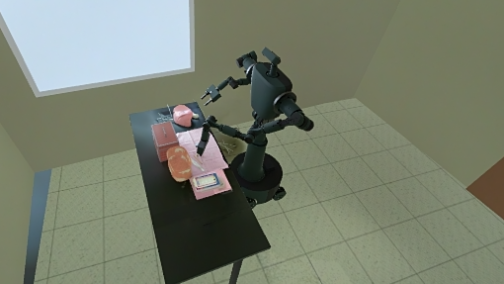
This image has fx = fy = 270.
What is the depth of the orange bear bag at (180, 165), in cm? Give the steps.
Actual span ≈ 24.5 cm
Edge pixels: (174, 146), (185, 180)
Span in the image = sqrt((185 - 174)^2 + (180 - 146)^2) = 36 px
Depth = focal length * actual span / span in the image = 270 * 24.5 / 36 = 183.8 cm
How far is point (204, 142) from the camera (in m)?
1.83
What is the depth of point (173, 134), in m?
1.88
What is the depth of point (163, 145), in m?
1.80
